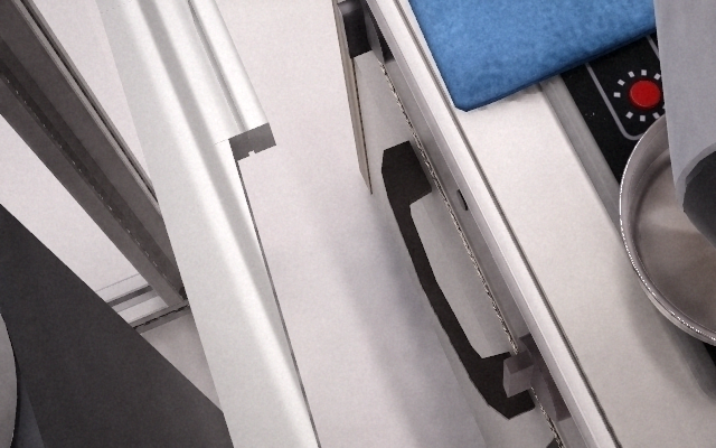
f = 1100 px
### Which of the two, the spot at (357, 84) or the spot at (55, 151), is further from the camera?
The spot at (357, 84).

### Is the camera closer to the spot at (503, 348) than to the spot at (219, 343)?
No.

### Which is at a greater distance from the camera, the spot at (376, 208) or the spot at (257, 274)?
The spot at (376, 208).

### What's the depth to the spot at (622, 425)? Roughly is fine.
Roughly 16 inches.

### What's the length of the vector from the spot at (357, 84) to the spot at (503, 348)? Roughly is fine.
Roughly 10 inches.

